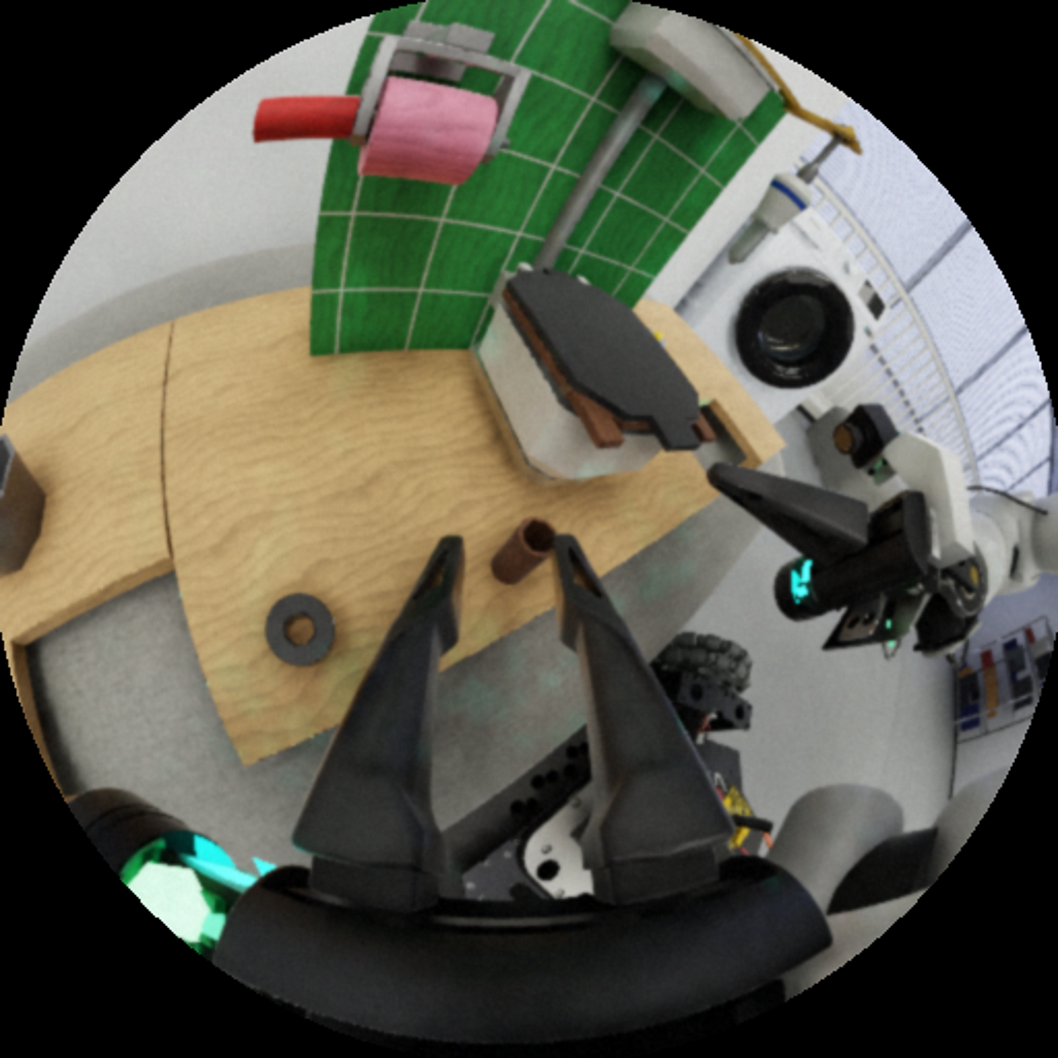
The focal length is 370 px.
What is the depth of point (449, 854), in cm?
27.4
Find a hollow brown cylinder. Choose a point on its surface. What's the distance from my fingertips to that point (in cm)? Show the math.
Where the fingertips would meet: at (512, 538), depth ≈ 9.5 cm
Hollow brown cylinder: at (523, 548), depth ≈ 12.1 cm
Ahead = object depth − fingertip depth = 12.1 − 9.5 = 2.6 cm
Right of the fingertips ≈ 0.3 cm
Down from the fingertips ≈ 0.4 cm
Distance = √(ahead² + right² + down²) = √(2.6² + 0.3² + 0.4²) = 2.6 cm
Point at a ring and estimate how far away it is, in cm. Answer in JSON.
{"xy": [317, 649], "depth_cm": 9.9}
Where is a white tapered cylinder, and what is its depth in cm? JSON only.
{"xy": [780, 203], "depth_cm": 9.2}
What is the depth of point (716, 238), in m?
0.754
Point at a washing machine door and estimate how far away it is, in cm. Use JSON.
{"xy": [794, 335], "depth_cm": 84.1}
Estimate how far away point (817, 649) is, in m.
0.849
